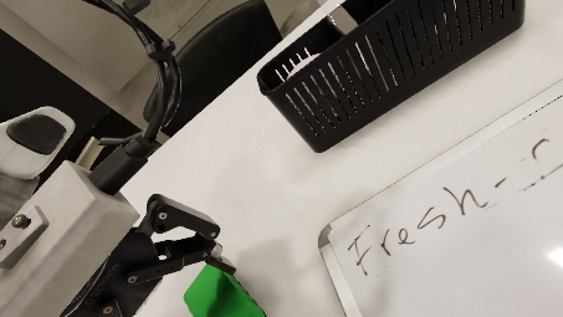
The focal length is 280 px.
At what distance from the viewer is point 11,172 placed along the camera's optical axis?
0.488 feet

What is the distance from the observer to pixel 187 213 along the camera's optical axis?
8.42 inches

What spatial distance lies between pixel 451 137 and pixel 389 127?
6.5cm

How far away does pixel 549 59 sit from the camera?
25.5cm

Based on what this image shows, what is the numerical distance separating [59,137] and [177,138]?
19.56 inches

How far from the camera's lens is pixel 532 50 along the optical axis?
27.0 cm

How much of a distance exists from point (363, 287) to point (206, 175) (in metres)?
0.34

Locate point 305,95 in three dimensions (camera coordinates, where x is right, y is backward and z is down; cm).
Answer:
(2.4, -29.0, -6.4)

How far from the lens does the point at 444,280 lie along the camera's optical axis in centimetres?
18.5

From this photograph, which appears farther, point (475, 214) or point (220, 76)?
point (220, 76)

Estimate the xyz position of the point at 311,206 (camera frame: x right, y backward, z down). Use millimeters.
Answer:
(33, -308, 55)

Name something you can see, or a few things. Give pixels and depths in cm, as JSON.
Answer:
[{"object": "green eraser", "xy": [229, 313], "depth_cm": 25.8}]

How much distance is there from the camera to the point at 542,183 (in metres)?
0.19

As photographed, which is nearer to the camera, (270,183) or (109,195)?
(109,195)

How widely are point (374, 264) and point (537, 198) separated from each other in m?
0.12

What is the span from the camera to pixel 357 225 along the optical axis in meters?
0.25

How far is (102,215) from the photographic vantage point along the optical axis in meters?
0.10

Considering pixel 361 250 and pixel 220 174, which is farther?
pixel 220 174
